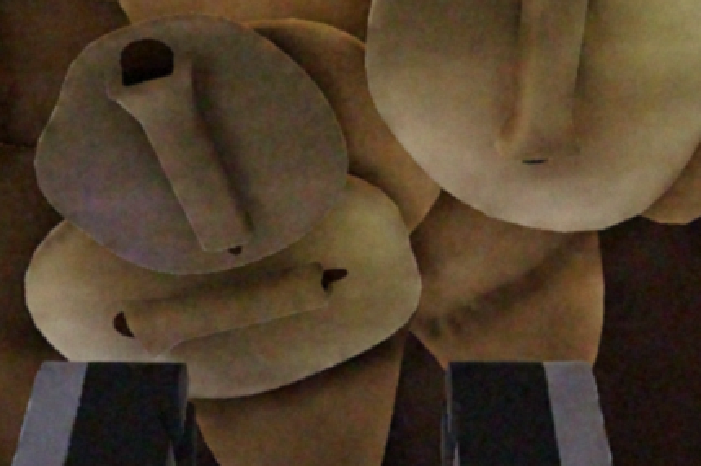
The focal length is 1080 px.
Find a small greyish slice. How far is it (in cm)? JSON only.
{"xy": [199, 167], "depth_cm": 18.7}
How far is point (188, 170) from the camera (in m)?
0.187
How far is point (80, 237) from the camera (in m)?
0.207
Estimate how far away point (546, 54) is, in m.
0.177
